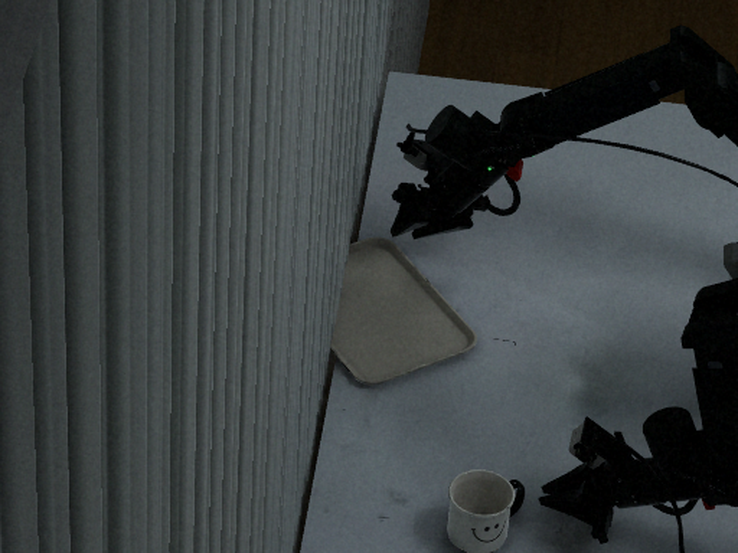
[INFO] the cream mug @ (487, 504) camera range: 337 cm
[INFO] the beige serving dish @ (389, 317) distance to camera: 365 cm
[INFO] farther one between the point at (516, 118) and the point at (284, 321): the point at (516, 118)
